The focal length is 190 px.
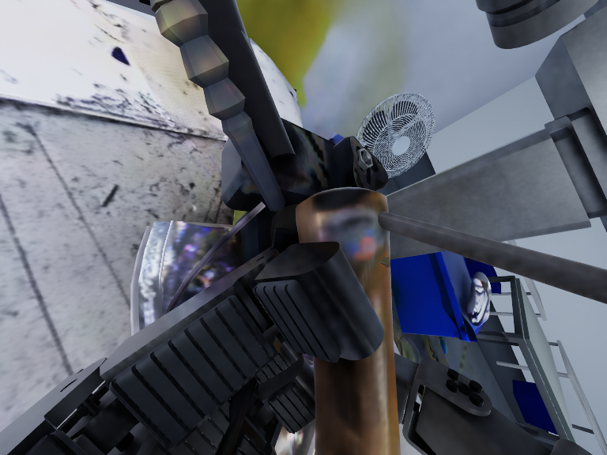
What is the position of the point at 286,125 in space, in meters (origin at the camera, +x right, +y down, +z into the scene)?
(-0.009, -0.053, 0.097)

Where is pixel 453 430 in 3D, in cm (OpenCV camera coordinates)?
(5.7, 7.7, 7.1)

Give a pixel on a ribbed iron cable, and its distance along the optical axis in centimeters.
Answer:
[195,40], 4.9 centimeters

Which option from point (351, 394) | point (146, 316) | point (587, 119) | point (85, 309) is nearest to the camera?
point (351, 394)

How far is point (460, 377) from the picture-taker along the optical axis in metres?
0.081

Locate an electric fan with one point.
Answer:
(398, 141)

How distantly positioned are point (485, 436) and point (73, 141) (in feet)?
0.996

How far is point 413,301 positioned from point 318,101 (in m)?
1.164

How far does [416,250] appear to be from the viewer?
38.0cm

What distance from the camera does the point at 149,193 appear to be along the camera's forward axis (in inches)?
6.96

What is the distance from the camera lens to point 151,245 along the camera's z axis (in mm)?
113

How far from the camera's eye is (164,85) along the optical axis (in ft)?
0.676

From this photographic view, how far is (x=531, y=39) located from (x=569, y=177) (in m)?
0.173

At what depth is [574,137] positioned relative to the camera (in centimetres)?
22.7

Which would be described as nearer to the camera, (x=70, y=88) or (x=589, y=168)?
(x=70, y=88)

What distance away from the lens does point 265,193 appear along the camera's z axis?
0.085 meters

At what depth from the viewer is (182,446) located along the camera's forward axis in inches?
2.37

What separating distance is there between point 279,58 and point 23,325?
0.837m

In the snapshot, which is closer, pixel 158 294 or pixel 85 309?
pixel 158 294
